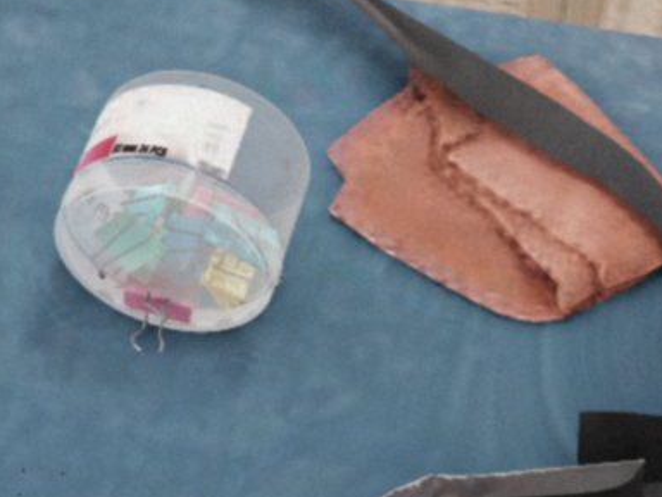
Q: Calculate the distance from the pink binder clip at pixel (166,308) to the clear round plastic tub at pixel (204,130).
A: From the pink binder clip at pixel (166,308) to the clear round plastic tub at pixel (204,130) it is 0.094 m.
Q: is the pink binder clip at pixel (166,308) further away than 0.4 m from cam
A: yes
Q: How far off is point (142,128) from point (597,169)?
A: The estimated distance from point (142,128) to point (597,169) is 0.228 m.
